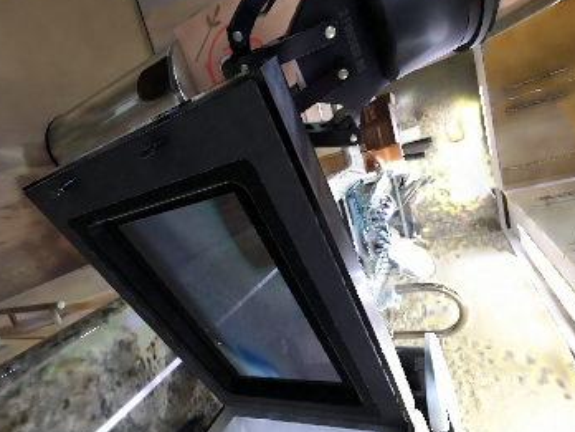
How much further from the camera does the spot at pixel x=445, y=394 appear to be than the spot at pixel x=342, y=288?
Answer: 0.24 metres.
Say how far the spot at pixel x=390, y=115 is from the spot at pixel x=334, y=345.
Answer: 1.57 metres.
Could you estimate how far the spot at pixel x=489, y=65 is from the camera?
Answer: 1.53 metres.
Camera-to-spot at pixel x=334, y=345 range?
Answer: 0.29 metres.
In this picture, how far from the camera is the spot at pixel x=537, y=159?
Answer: 1.54 metres.
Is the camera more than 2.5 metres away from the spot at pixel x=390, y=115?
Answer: No.
